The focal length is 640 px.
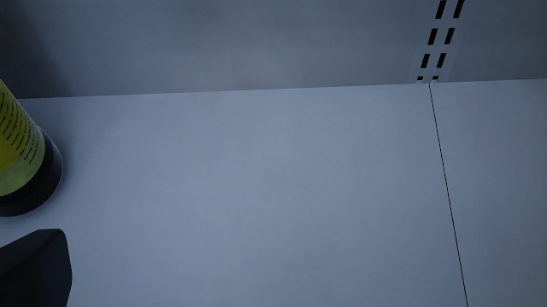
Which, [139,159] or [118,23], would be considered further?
[139,159]

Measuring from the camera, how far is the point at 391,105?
1.444 feet

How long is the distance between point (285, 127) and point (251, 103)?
31 millimetres

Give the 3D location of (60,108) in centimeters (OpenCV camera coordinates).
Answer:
(-14.9, -3.1, 44.7)

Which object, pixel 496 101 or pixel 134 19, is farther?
pixel 496 101

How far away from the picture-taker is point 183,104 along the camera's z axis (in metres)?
0.45

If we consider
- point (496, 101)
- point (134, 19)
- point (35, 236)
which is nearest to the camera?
point (35, 236)

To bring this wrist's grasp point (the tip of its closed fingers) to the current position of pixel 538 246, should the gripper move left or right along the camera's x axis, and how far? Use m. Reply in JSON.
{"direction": "right", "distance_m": 0.153}

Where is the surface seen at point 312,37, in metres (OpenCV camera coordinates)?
(0.024, -0.073, 0.399)

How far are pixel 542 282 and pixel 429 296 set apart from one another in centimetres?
6.8

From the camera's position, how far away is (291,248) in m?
0.39

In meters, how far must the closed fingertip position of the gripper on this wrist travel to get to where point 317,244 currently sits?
0.29

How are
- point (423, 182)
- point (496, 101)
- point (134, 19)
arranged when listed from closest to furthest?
1. point (134, 19)
2. point (423, 182)
3. point (496, 101)

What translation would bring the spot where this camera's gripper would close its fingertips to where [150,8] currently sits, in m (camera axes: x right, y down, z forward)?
(-0.081, -0.101, 0.265)

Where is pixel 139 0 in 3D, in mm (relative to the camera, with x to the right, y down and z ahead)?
(-77, -88, 366)

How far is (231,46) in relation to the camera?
1.330ft

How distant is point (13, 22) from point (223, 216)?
0.17m

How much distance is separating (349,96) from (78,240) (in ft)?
0.67

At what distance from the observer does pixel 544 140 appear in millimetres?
424

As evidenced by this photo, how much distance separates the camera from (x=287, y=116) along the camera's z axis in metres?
0.44

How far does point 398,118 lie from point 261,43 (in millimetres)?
108

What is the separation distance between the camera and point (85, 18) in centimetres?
37.8

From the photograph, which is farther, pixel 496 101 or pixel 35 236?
pixel 496 101

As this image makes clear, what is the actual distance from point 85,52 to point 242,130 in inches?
4.46

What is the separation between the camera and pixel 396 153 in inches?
16.61

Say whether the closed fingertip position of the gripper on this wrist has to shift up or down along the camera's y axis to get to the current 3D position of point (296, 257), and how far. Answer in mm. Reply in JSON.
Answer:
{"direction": "down", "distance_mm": 48}

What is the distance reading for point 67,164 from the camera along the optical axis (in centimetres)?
42.5
